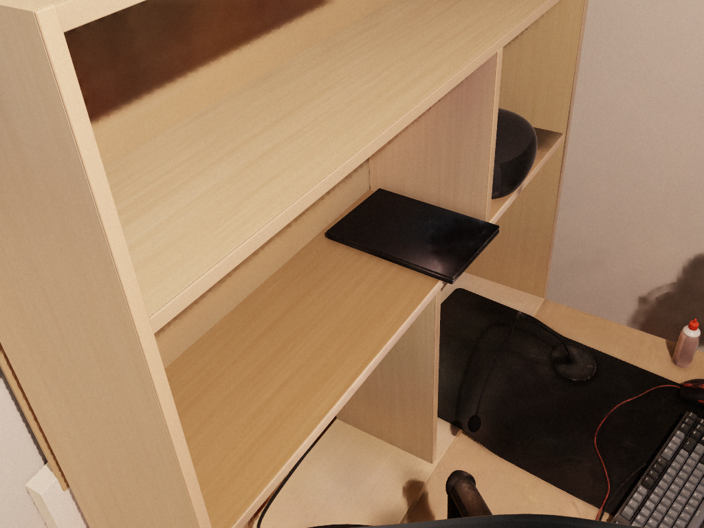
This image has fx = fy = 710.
- What's the camera's distance to the bottle at (687, 352)? No need to be exact.
- 5 ft
- distance from point (33, 351) to point (529, 335)? No need to be exact.
- 4 ft
- For this image, determine the depth of point (581, 291). No need to be exact.
- 7 ft
- the depth at the black microphone stand at (581, 359)? No need to be exact.
- 5 ft
- Next, the distance between point (581, 299) and the black microphone stand at (581, 359). No need to be exact.
- 2 ft
- dist the bottle at (687, 352) to point (393, 454)? No need to be exact.
- 2 ft
